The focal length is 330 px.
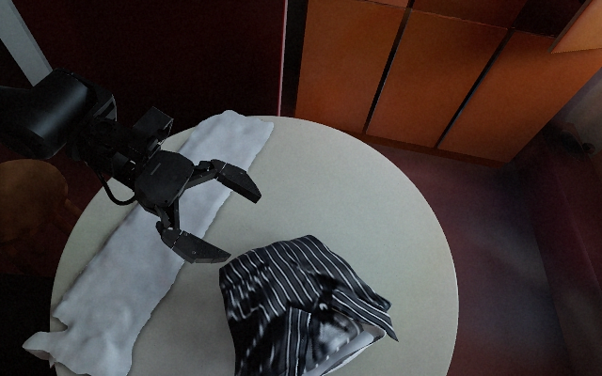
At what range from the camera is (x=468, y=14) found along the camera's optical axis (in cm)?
123.3

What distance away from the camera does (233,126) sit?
2.838 ft

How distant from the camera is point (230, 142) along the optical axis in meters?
0.829

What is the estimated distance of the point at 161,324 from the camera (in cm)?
57.5

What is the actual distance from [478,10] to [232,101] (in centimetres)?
97.4

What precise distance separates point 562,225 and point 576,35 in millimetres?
805

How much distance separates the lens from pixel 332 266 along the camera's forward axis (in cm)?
55.6

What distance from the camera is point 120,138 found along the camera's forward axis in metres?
0.441

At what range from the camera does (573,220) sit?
1409 millimetres

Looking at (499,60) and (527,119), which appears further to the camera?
(527,119)

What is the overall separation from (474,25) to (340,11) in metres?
0.520

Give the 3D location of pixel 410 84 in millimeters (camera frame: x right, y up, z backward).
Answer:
(508, 482, -1509)

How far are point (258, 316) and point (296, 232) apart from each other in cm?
23.8

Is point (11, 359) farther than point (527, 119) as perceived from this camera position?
No

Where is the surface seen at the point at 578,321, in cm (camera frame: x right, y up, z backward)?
(108.8, -52.3, -127.8)

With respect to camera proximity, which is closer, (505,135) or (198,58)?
(198,58)

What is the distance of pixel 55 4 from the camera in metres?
0.919
